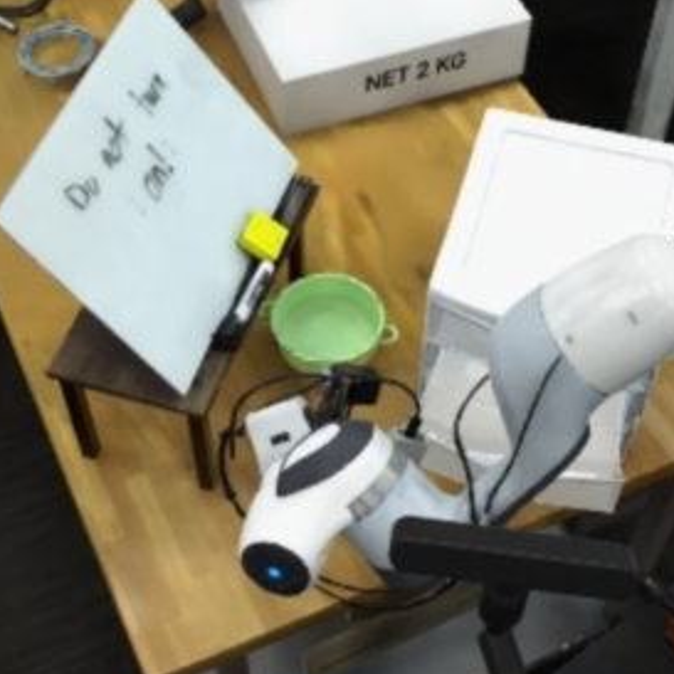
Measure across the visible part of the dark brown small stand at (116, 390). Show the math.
Physical span ≈ 20.2 cm
Edges: (47, 372), (209, 415)
Span in pixels = √((209 − 47)² + (415 − 372)²) = 168 px
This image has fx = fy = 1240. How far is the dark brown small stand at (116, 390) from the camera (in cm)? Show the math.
Distance = focal length × physical span / span in pixels = 1240 × 20.2 / 168 = 149.1 cm
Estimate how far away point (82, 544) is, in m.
2.36
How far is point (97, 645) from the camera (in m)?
2.25
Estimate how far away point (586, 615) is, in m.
2.23
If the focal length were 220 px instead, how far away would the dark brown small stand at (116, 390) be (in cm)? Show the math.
Distance = focal length × physical span / span in pixels = 220 × 20.2 / 168 = 26.5 cm
